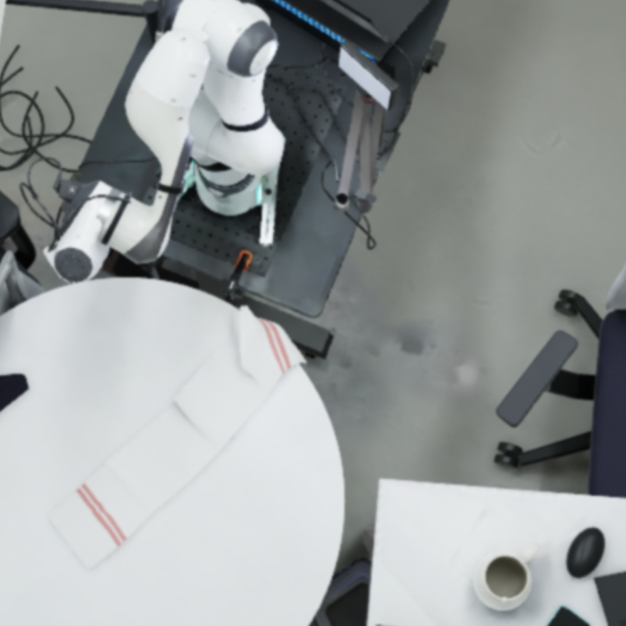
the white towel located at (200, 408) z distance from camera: 3.3 metres
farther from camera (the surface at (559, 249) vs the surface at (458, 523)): the surface at (559, 249)
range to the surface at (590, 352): 4.1 metres
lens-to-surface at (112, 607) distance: 3.2 metres
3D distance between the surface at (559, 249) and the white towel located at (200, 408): 1.3 metres
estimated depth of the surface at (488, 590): 3.1 metres
